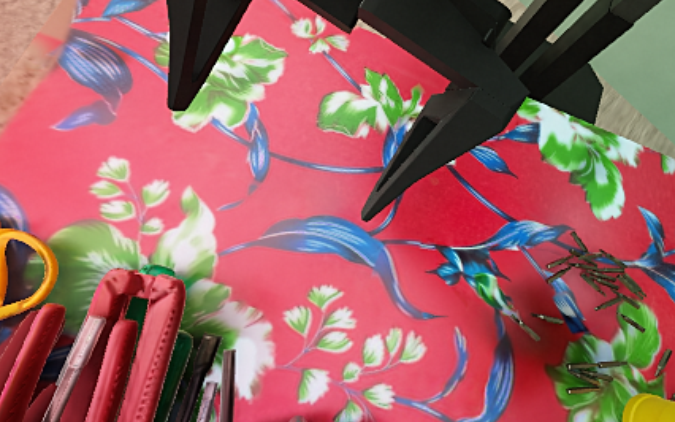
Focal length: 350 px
Question: Which one is closer to the lens, the metal rod seen at (206, 400) or the red handled cutters seen at (10, 400), in this image?
Answer: The red handled cutters.

Question: From the camera, how far is the surface at (580, 243) (millimetres)?
Answer: 288 mm.

Question: Can you tell how far the surface at (465, 11) is from the camera (millimetres)?
Answer: 119 mm.

Question: Not the pixel distance, the real one: how far is the red handled cutters seen at (10, 400) from the surface at (474, 35) (millimetres)?
Answer: 267 mm.

Question: Depth estimate for the surface at (474, 35), please. (Unit: millimetres)
Answer: 122 mm.

Question: Could you estimate how far the surface at (68, 379) is from the camera (millimetres)?
Answer: 184 mm.

Question: The surface at (133, 291) — depth (millimetres)?
Answer: 201 mm.

